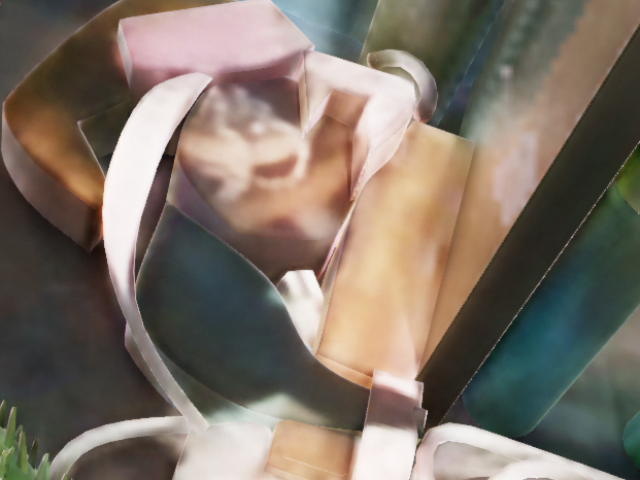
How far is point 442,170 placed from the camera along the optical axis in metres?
0.39

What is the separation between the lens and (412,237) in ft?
1.19

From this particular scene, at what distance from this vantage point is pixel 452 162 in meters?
0.39

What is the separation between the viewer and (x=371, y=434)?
29.9cm

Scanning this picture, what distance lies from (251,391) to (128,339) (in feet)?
0.20

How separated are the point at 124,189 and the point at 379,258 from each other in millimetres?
97

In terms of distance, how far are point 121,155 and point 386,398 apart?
12.2 centimetres

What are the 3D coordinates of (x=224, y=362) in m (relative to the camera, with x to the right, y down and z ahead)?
(-0.032, 0.041, 0.324)

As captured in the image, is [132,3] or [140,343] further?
[132,3]

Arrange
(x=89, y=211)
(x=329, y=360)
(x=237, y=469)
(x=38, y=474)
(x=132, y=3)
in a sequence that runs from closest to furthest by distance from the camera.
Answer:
(x=38, y=474) < (x=237, y=469) < (x=329, y=360) < (x=89, y=211) < (x=132, y=3)

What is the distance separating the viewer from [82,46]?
15.69 inches

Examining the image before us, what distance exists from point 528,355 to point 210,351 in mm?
111

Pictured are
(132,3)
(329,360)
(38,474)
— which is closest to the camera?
(38,474)

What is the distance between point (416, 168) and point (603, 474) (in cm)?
14.0

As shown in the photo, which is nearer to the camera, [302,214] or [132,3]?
[302,214]

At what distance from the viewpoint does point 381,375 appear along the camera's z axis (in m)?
0.32

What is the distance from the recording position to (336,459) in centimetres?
30.4

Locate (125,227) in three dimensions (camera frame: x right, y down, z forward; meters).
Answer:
(-0.065, -0.004, 0.319)

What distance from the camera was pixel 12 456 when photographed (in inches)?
11.40

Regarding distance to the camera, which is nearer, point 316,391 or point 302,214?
point 316,391

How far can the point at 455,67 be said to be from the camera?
43.9 centimetres

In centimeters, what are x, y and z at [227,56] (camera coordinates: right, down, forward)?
(-3.8, -7.6, 39.1)
